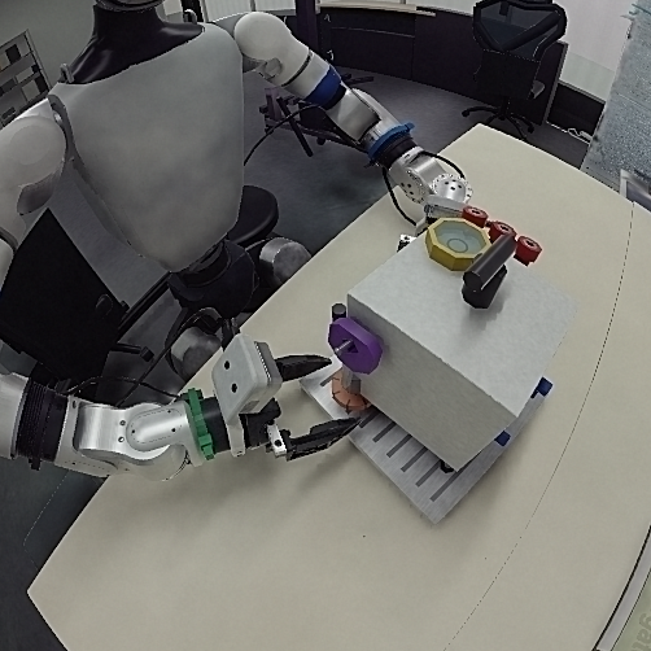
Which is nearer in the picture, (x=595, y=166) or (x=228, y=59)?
(x=228, y=59)

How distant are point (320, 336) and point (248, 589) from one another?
28.6 centimetres

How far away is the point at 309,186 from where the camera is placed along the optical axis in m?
1.867

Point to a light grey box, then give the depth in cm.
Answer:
(435,350), 20.6 cm

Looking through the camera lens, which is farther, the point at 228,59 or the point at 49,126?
the point at 228,59

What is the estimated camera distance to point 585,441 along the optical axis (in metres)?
0.315

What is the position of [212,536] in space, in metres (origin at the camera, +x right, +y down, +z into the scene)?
(-0.117, 0.205, 0.302)

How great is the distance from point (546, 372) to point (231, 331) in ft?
1.148

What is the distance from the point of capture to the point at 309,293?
45.6cm

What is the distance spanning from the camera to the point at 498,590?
0.246 metres

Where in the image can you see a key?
(363,357)

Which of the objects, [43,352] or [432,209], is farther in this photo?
[43,352]

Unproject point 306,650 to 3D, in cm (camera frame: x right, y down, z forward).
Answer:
(-2.4, 29.4, 23.4)

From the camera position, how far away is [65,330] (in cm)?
91.0

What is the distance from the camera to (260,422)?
0.280m

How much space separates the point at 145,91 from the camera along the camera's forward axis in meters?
0.253

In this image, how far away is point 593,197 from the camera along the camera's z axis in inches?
22.08

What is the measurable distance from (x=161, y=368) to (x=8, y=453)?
1.195m

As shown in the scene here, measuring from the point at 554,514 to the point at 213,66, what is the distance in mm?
572
